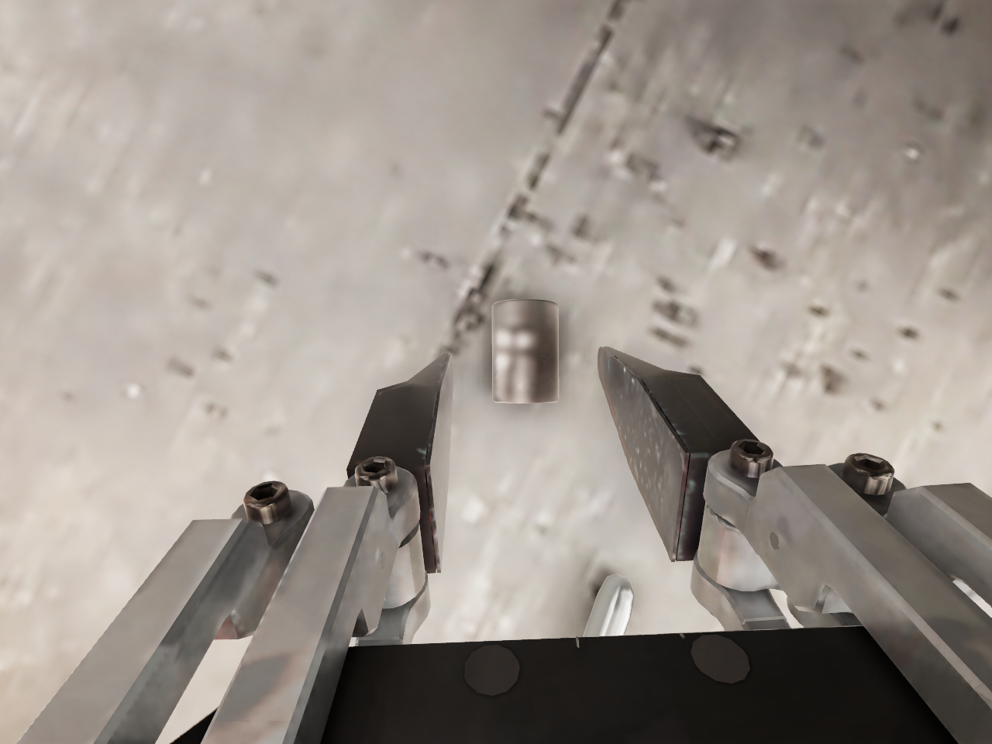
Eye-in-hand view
distance from camera to the small metal cylinder: 13.0 cm.
width across the small metal cylinder: 1.7 cm.
the small metal cylinder length: 2.5 cm.
